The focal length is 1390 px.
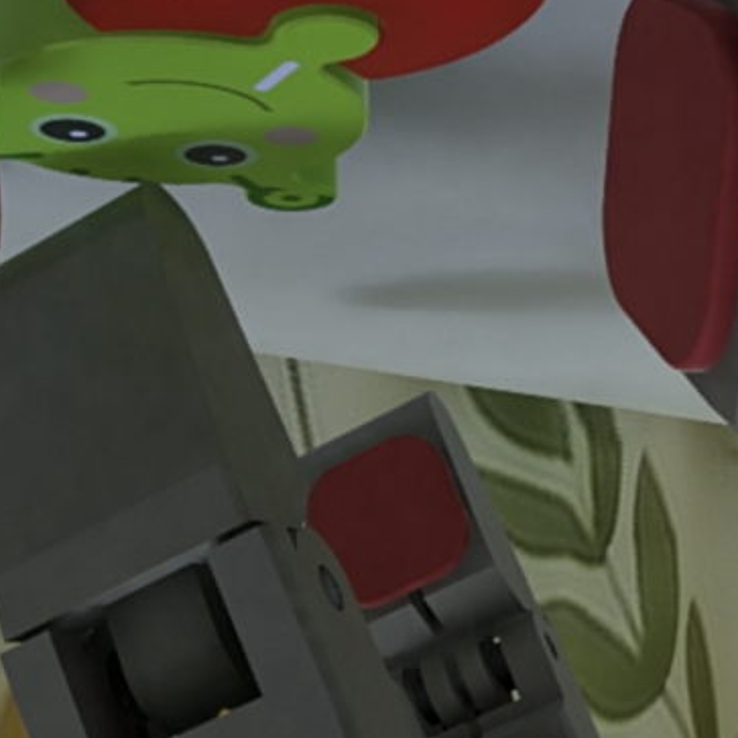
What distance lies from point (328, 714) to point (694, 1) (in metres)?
0.082

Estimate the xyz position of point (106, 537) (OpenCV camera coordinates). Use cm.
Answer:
(-3.0, 1.9, 16.0)

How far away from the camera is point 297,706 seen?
150mm

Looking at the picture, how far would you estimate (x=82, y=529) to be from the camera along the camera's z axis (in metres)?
0.161

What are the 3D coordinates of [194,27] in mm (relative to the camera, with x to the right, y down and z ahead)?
(-19, -37, 148)

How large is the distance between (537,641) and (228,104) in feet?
0.460

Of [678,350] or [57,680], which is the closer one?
[678,350]

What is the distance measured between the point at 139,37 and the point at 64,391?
4.5 cm

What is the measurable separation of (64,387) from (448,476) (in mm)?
123

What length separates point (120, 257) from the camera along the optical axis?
17.1cm

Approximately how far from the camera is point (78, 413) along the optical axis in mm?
166

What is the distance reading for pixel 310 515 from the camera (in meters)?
0.286

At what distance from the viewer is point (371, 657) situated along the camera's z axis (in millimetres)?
166

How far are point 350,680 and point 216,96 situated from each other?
70 millimetres

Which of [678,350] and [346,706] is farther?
[346,706]

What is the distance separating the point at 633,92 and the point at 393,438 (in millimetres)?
163

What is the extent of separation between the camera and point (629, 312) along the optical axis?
13.2 centimetres

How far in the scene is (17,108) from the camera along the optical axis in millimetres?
168

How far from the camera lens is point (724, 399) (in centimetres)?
11.6

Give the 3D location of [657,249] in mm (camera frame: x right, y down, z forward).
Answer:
(25, -11, 123)
